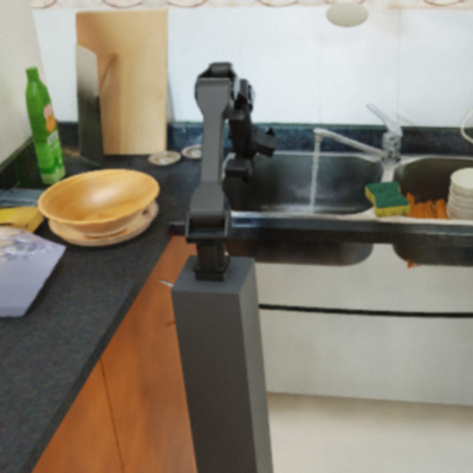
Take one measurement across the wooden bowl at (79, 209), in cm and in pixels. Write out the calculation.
Actual span: about 24.7 cm
Edges: (40, 212), (156, 196)
Span in the image = sqrt((156 - 40)^2 + (212 - 196)^2) = 117 px
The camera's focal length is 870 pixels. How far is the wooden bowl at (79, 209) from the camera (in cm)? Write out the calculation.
Depth = focal length * actual span / span in the image = 870 * 24.7 / 117 = 183.7 cm
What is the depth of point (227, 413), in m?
1.859
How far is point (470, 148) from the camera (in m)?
2.224
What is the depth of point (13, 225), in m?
1.912
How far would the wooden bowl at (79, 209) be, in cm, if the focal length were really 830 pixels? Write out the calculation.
Depth = focal length * actual span / span in the image = 830 * 24.7 / 117 = 175.2 cm
